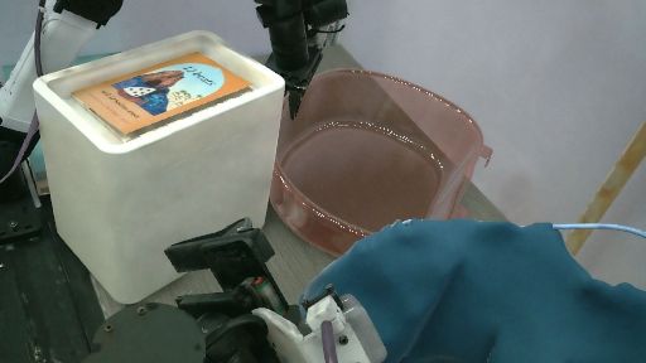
**Estimate depth: the light blue hanger at column 602, row 226. I need it in centimeters. Number only.**
42.4

**Looking at this photo, what's the depth of the wooden clothes rack at column 635, row 153, in centimeters? Number only.**
77.7

**What's the distance to pixel column 271, row 288 from the camera position, in centimeters? Number only.**
39.2

**Looking at this photo, what's the depth of the white box at column 173, row 192, in centimeters? Number only.**
74.4

